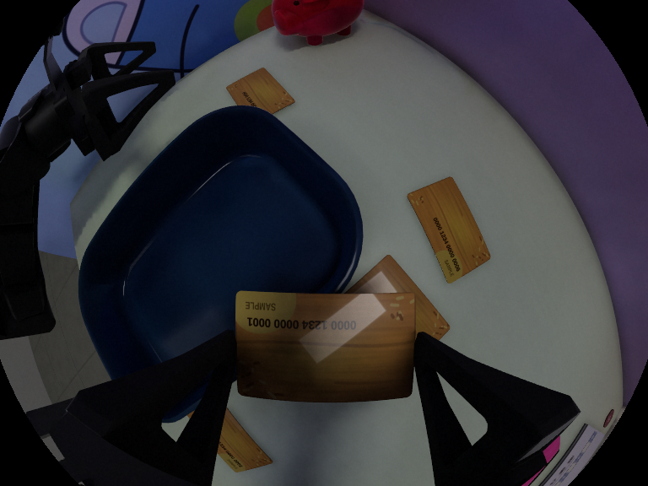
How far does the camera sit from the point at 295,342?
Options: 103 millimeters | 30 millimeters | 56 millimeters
103 millimeters

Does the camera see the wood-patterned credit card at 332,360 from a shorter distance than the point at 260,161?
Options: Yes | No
Yes

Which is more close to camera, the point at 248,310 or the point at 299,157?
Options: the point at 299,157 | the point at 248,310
the point at 248,310

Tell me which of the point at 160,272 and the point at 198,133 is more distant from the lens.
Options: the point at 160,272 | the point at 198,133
the point at 160,272

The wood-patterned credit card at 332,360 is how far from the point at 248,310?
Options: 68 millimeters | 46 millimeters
46 millimeters

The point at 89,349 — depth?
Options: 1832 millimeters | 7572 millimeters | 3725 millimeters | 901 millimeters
901 millimeters

